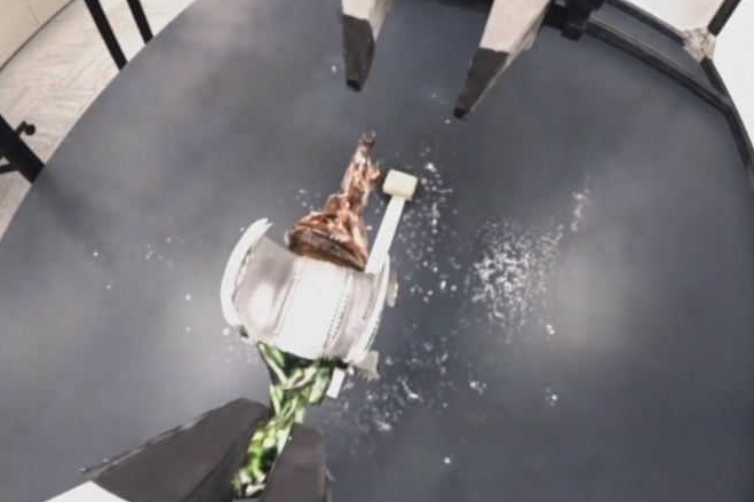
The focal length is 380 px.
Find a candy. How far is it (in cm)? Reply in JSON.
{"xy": [336, 312], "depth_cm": 7.8}
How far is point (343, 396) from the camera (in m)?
0.203
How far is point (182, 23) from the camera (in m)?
0.339
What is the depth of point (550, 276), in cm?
23.2
